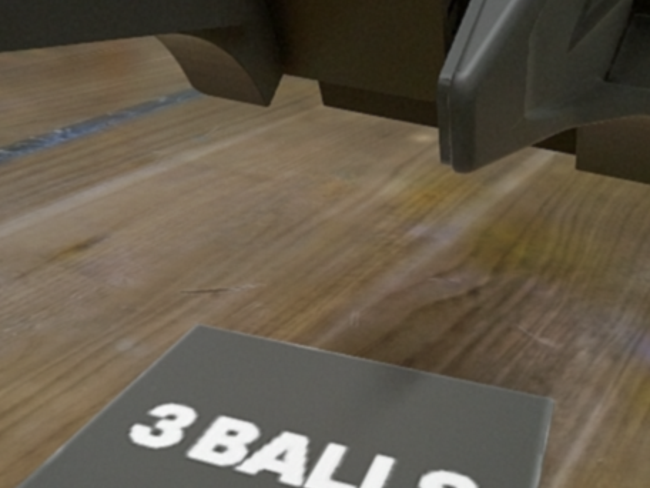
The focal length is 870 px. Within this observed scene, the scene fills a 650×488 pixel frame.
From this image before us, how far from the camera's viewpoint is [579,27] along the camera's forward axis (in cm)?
10.2

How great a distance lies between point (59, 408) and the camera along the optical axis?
300 millimetres

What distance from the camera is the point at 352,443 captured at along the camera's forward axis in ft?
0.276

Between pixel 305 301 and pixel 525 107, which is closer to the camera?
pixel 525 107

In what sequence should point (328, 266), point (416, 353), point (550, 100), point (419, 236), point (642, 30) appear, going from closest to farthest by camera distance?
point (550, 100), point (642, 30), point (416, 353), point (328, 266), point (419, 236)

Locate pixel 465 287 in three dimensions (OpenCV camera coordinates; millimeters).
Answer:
(67, 21, 418)

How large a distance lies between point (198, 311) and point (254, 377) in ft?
0.920

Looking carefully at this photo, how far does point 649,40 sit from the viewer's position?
5.86 inches

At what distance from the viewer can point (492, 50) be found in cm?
7.3

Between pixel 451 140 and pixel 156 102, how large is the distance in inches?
23.33

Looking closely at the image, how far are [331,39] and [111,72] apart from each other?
552 mm

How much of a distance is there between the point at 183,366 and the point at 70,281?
30.3 centimetres

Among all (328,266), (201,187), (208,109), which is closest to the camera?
(328,266)

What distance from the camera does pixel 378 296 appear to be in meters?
0.401

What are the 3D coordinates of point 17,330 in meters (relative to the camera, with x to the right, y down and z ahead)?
(-0.124, 0.035, 0.343)

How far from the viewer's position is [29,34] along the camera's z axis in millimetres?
116

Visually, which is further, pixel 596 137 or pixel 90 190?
pixel 90 190

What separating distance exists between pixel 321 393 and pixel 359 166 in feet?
1.546

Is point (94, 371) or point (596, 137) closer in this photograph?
point (596, 137)

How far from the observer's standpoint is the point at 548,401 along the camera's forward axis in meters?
0.094

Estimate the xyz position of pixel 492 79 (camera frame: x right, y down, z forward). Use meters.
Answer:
(0.014, -0.014, 0.074)

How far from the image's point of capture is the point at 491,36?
7.3 cm

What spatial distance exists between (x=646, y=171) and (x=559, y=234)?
32.0 cm
